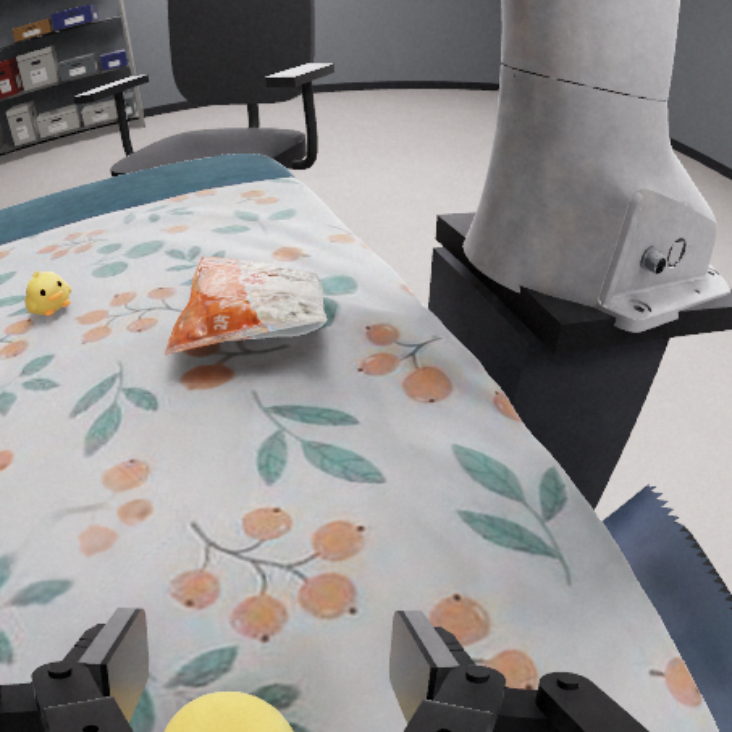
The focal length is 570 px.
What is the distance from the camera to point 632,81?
28.4 centimetres

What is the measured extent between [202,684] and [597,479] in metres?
0.414

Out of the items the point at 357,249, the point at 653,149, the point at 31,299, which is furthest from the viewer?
the point at 357,249

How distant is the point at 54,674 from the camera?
0.084 meters

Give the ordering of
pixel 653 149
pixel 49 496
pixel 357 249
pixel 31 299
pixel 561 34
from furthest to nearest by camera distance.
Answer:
pixel 357 249
pixel 31 299
pixel 653 149
pixel 561 34
pixel 49 496

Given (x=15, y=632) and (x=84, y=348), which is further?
(x=84, y=348)

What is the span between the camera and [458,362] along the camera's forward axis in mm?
321

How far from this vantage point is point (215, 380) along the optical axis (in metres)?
0.308

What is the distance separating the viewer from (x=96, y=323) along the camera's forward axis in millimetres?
362

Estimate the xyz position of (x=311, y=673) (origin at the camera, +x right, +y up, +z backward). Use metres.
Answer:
(-0.017, -0.107, -0.179)

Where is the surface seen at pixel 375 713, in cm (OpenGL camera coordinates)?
(0.7, -11.6, -16.8)

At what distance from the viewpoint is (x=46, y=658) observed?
17.1 centimetres

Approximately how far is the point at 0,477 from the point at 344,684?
0.668ft

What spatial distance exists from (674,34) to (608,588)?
1.030ft

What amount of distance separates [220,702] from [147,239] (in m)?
0.413

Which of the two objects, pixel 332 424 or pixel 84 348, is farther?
pixel 84 348

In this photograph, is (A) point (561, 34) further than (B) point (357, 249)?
No

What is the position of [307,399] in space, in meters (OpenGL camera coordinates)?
(-0.031, -0.018, -0.299)

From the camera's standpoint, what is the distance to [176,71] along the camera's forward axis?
62.13 inches

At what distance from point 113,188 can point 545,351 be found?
20.41 inches

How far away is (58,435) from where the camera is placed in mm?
274

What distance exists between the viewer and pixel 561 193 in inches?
13.06

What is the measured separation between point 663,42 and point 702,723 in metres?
0.341
